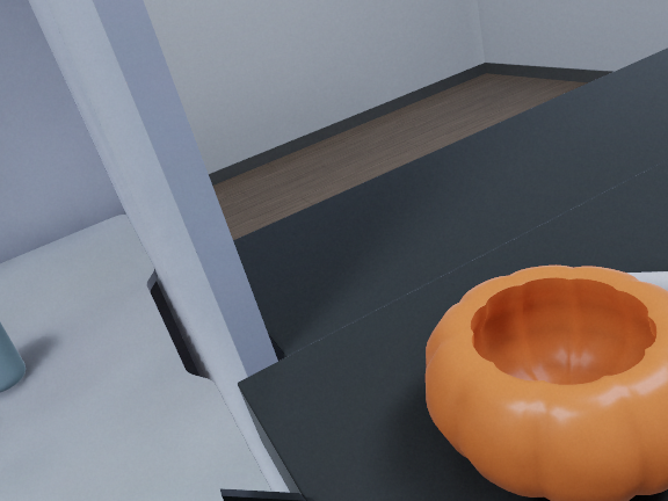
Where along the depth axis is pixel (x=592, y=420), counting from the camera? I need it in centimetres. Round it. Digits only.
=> 15
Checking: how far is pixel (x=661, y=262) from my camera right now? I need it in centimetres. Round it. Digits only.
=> 27
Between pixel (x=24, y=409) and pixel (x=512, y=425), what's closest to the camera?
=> pixel (x=512, y=425)
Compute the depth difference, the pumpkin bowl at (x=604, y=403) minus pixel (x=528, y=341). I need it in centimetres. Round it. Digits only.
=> -7
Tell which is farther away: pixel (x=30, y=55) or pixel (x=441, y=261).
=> pixel (x=30, y=55)
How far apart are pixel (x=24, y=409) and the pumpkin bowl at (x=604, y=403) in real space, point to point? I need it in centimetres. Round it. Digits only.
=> 82
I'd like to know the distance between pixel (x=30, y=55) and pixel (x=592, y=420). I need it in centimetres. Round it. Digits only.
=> 136
